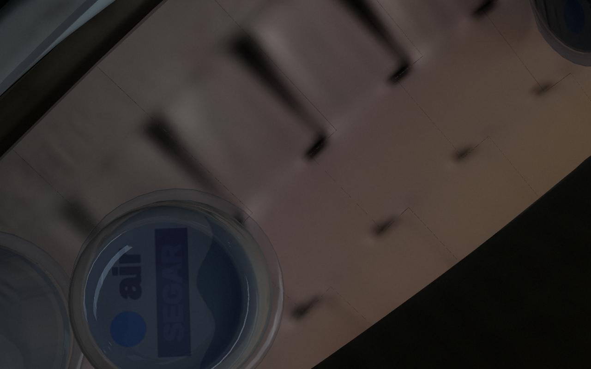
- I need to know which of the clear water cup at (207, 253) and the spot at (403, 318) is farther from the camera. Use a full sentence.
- Of the clear water cup at (207, 253) and the spot at (403, 318), the more distant from the viewpoint is the clear water cup at (207, 253).
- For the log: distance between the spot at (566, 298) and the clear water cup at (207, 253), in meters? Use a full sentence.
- Measured in 3D, the distance from the spot at (566, 298) to the clear water cup at (207, 253) is 0.111 m.
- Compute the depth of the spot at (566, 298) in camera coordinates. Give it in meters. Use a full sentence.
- The depth at the spot at (566, 298) is 0.141 m.
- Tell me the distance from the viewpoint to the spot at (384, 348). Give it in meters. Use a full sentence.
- Along the camera's viewing axis, the spot at (384, 348) is 0.159 m out.
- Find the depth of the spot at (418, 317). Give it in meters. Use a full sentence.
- From the lens, the spot at (418, 317) is about 0.162 m away.
